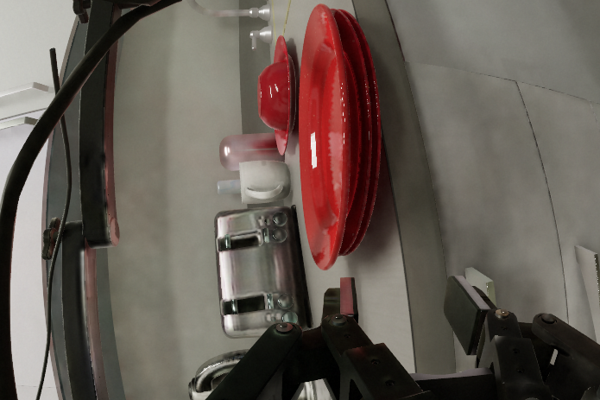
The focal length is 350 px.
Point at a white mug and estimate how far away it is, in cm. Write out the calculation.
Pixel: (254, 184)
Opposite edges: (240, 182), (290, 182)
Apparent size = 290 - 240 = 50 px
Real size ≈ 11.2 cm
Distance = focal length × real size / apparent size = 350 × 11.2 / 50 = 78.4 cm
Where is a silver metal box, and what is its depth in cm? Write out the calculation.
Pixel: (257, 300)
Opposite edges: (217, 276), (303, 265)
Apparent size = √((303 - 217)² + (276 - 265)²) = 87 px
Real size ≈ 17.4 cm
Distance = focal length × real size / apparent size = 350 × 17.4 / 87 = 70.0 cm
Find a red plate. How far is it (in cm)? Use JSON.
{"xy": [326, 193], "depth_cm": 39.7}
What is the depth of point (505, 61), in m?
0.38
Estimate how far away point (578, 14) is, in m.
0.48
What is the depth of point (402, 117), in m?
0.29
